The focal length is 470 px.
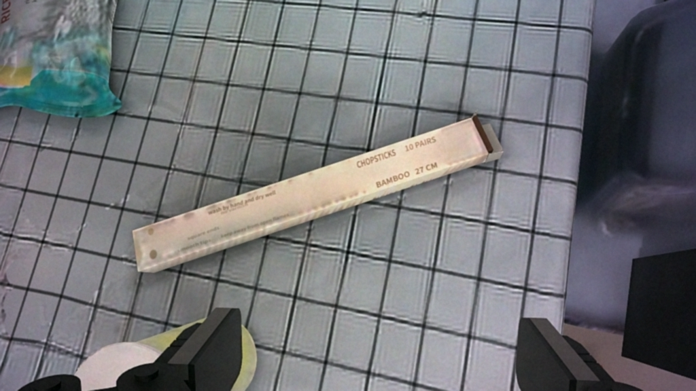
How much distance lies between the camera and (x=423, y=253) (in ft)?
1.33

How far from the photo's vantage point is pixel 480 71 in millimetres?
431

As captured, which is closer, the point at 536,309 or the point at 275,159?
the point at 536,309

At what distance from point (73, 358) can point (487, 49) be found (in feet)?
1.58

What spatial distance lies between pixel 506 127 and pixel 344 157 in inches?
5.78

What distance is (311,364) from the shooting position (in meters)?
0.40

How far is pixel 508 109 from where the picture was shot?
420 millimetres

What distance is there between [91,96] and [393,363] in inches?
15.26

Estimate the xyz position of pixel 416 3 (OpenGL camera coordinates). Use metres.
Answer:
(0.066, 0.187, -0.455)

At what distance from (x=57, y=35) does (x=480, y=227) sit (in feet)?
1.48

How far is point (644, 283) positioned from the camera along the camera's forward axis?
63.5cm

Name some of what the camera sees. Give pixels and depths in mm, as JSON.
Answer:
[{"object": "long white cardboard box", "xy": [339, 182], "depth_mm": 404}]

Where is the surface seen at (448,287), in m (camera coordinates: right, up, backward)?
(0.086, -0.078, -0.397)

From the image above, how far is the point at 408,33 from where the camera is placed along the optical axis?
0.45 meters

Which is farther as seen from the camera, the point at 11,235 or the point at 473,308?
the point at 11,235

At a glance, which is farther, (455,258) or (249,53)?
(249,53)

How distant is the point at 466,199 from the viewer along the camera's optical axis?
0.41 m

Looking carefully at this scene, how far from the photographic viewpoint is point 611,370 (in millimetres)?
957
